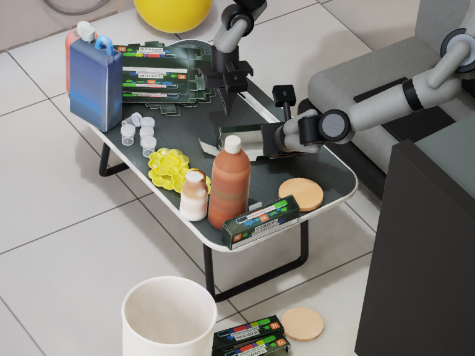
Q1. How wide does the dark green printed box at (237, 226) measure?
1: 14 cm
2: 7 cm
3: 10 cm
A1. 2

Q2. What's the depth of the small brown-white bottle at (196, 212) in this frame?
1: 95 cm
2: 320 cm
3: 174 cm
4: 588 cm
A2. 2

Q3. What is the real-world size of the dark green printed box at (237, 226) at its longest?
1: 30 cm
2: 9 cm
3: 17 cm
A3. 3

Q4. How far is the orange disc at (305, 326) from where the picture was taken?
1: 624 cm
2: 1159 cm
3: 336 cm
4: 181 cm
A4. 3

